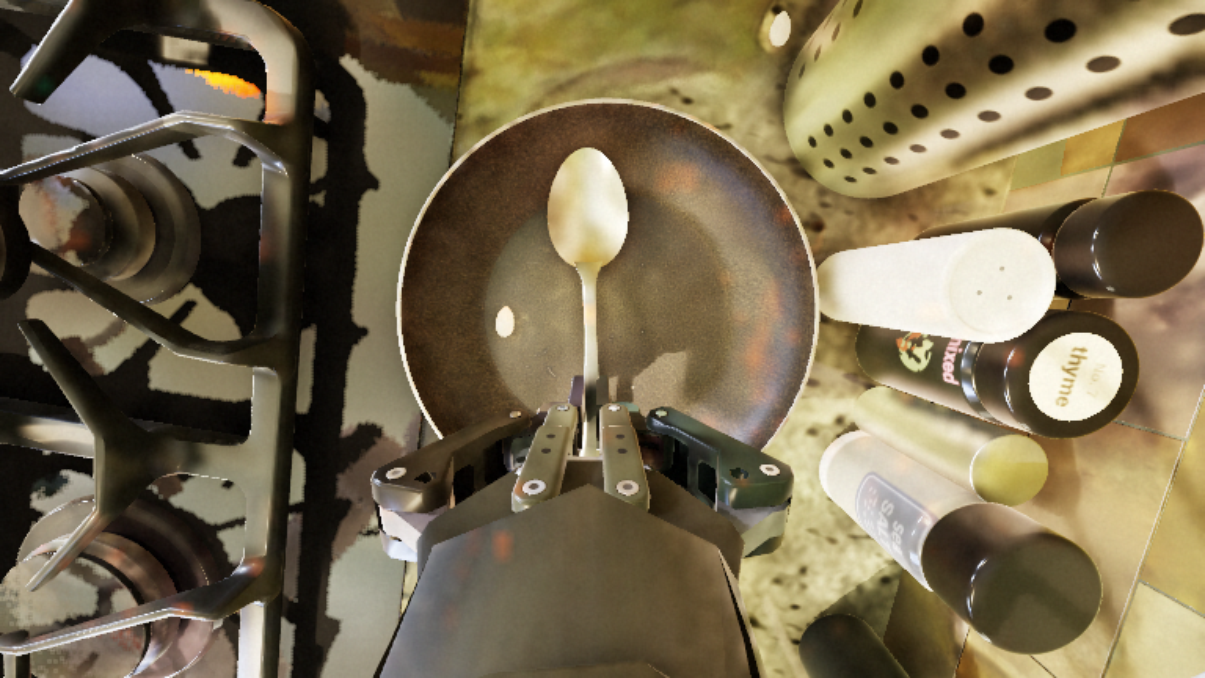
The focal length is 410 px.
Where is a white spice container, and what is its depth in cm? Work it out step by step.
Pixel: (926, 295)
Edges: (930, 238), (943, 335)
Size in pixels = sqrt((943 - 930)**2 + (335 - 238)**2) = 98 px
True size ~ 3.7 cm
Depth = focal length * true size / size in pixels = 410 * 3.7 / 98 = 15.5 cm
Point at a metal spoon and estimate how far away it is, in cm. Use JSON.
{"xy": [581, 195], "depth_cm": 20.5}
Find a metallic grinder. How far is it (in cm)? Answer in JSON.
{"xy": [993, 457], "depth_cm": 15.8}
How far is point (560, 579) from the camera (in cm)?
6.1
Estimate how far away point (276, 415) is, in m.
0.213
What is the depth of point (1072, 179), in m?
0.191
